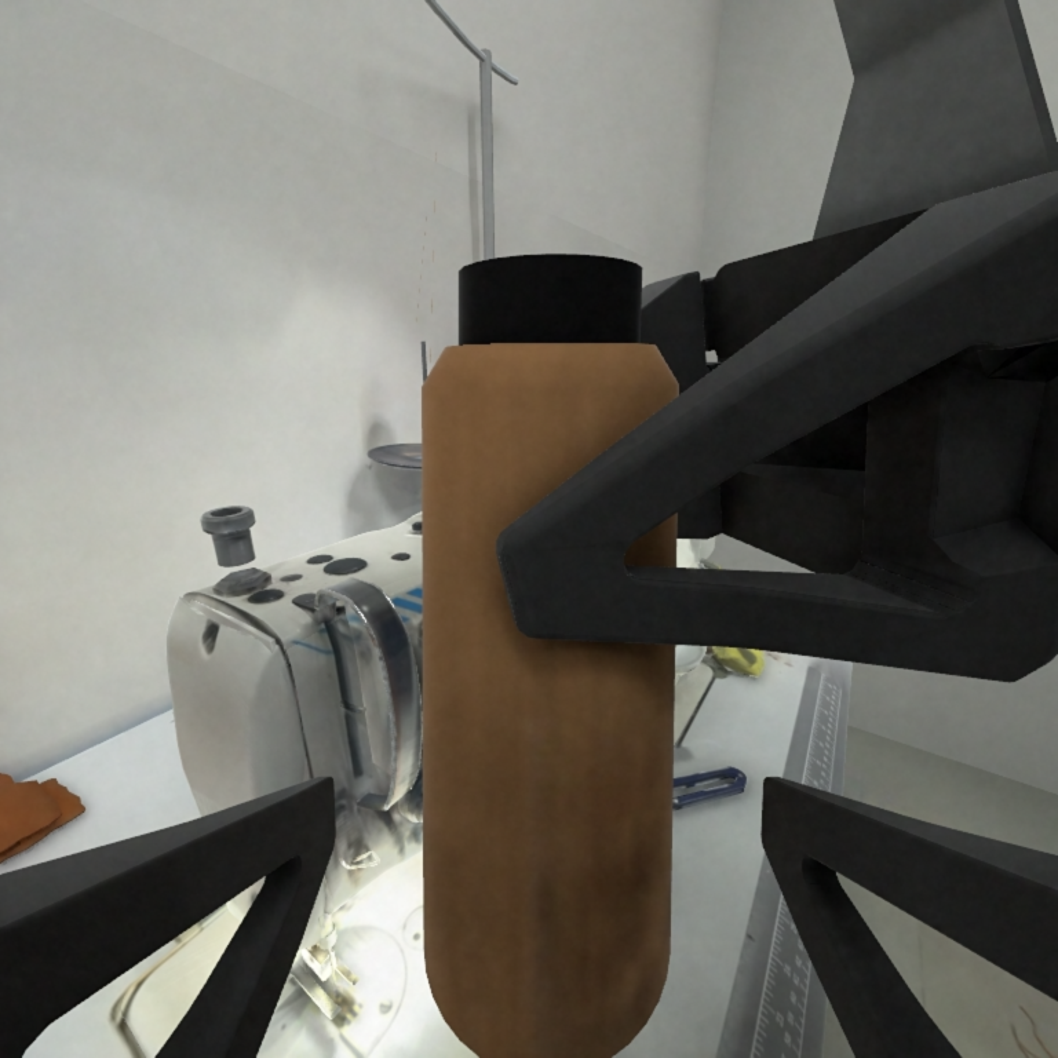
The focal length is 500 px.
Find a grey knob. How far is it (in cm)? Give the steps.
Location: (233, 526)
Edge pixels: (225, 507), (236, 565)
Span in pixels = √((236 − 225)² + (565 − 507)²) = 59 px
True span ≈ 2.3 cm
Distance = focal length × true span / span in pixels = 500 × 2.3 / 59 = 19.5 cm
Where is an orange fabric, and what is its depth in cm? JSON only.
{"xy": [65, 799], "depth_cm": 35.5}
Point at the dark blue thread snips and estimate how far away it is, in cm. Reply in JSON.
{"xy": [714, 774], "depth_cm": 37.7}
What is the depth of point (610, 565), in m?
0.063
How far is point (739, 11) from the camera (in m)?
1.245
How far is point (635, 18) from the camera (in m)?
0.937
